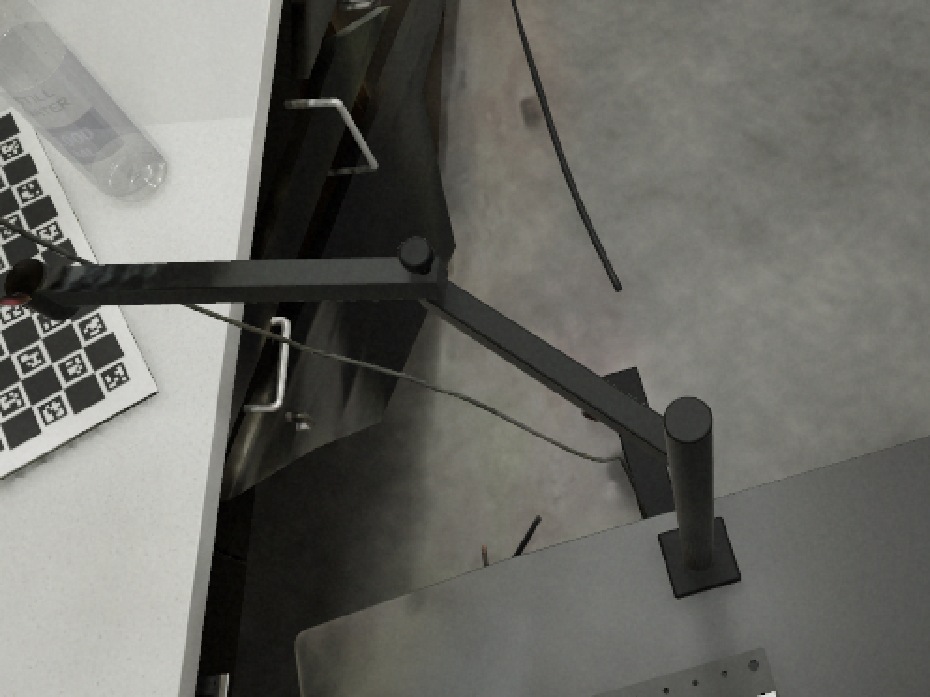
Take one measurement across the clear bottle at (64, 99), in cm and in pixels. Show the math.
Physical size ≈ 7.0 cm
Edge pixels: (33, 127), (95, 73)
Apparent size = √((95 - 33)² + (127 - 73)²) = 82 px
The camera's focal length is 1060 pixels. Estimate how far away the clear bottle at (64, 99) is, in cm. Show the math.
Distance from the camera = focal length · physical size / apparent size = 1060 · 7.0 / 82 = 90.5 cm
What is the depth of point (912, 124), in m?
1.98
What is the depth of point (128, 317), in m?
0.99
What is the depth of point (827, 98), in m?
2.03
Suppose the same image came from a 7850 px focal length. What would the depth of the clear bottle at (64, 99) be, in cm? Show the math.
Distance from the camera = focal length · physical size / apparent size = 7850 · 7.0 / 82 = 670.1 cm
